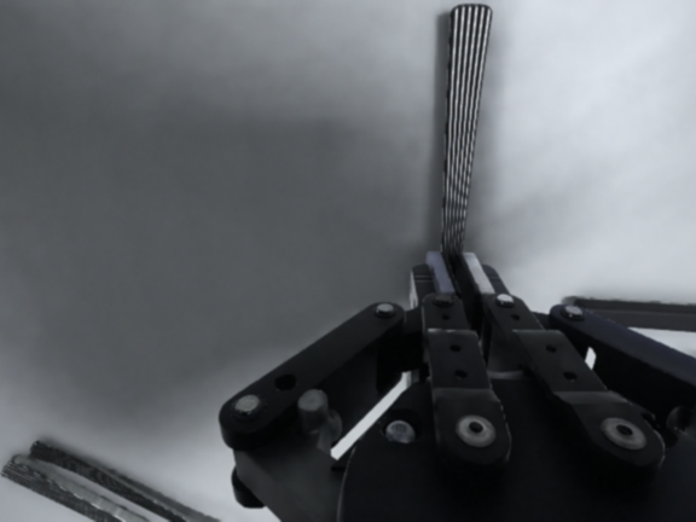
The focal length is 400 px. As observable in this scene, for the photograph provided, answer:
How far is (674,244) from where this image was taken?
0.535 ft

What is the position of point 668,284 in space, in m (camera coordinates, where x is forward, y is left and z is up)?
(0.171, -0.144, -0.011)

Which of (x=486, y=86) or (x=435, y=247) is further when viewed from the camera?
(x=435, y=247)

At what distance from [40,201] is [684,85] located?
0.828ft

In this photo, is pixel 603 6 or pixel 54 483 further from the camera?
pixel 54 483

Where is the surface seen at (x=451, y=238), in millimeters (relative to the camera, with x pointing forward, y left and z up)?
(156, -41, 9)

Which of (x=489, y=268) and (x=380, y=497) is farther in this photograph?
(x=489, y=268)

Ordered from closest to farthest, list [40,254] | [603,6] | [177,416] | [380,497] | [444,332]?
[380,497] < [444,332] < [603,6] < [40,254] < [177,416]

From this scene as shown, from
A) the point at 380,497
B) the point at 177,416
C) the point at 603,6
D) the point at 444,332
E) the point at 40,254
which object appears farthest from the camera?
the point at 177,416

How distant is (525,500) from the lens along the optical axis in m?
0.063

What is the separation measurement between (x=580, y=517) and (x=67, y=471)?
0.268 m

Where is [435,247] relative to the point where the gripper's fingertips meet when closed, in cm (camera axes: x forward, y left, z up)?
(0.4, 0.5, 1.1)

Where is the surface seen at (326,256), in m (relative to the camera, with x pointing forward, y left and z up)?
(0.174, 0.009, 0.002)

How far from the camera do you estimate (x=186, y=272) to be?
7.13 inches

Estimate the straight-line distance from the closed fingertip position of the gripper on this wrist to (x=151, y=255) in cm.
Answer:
12.7

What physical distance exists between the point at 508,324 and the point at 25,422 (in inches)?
9.68

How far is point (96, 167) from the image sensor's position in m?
0.165

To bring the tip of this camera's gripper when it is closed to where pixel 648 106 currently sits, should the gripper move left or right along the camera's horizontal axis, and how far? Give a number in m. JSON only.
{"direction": "right", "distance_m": 0.070}

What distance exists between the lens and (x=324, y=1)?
137mm

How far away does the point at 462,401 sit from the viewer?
2.89 inches

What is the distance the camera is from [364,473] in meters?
0.069

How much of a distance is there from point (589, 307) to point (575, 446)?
0.113 metres

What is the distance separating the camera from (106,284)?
0.186m

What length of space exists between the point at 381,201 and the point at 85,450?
0.208m

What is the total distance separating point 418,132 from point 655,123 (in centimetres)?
9.0

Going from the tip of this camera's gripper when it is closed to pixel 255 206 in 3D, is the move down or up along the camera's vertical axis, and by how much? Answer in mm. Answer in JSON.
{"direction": "up", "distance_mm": 28}

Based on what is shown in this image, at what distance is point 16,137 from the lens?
16.2 centimetres
